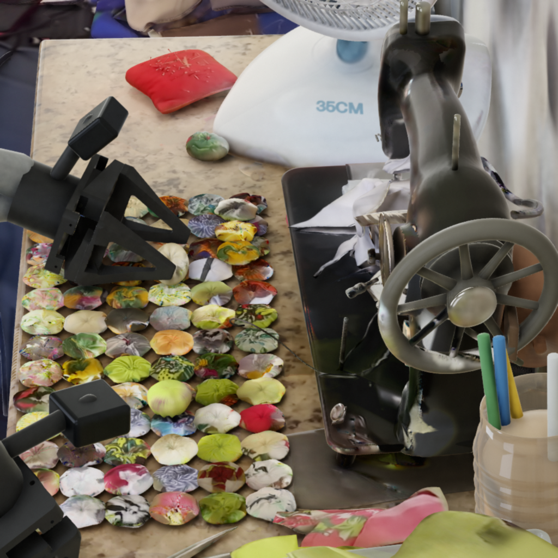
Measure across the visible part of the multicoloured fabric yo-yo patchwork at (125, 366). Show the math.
Real size ≈ 20.3 cm
Edges: (18, 376), (270, 353)
Apparent size = sqrt((270 - 18)^2 + (376 - 353)^2) = 253 px
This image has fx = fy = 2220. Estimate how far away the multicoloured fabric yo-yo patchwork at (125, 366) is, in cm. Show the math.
Depth = focal length * real size / apparent size = 2220 * 20.3 / 253 = 178.1 cm
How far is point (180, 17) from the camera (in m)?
2.435
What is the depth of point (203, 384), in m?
1.749
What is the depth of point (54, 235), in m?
1.853
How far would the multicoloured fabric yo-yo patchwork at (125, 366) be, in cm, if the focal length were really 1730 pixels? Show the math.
Depth = focal length * real size / apparent size = 1730 * 20.3 / 253 = 138.8 cm
